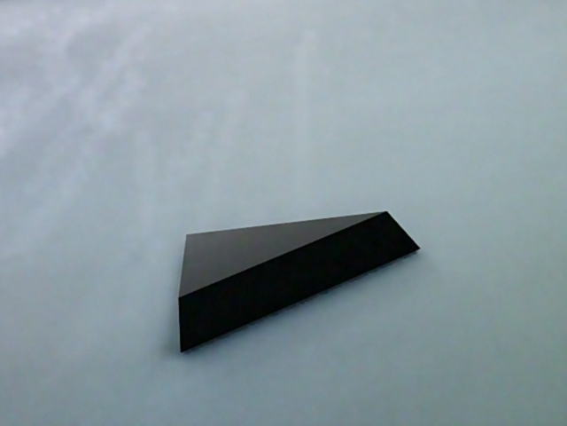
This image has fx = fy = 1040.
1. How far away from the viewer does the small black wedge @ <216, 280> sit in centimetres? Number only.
23.1
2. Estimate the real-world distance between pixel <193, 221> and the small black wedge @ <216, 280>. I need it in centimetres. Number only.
11.0
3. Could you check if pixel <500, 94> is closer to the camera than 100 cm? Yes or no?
yes
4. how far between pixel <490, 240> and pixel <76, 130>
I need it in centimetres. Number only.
35.3
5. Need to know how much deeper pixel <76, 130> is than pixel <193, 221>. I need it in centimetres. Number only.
23.2
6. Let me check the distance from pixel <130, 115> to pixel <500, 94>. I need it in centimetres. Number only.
23.0
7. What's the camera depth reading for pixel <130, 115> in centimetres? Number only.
58.5
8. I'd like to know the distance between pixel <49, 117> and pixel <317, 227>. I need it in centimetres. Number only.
41.7
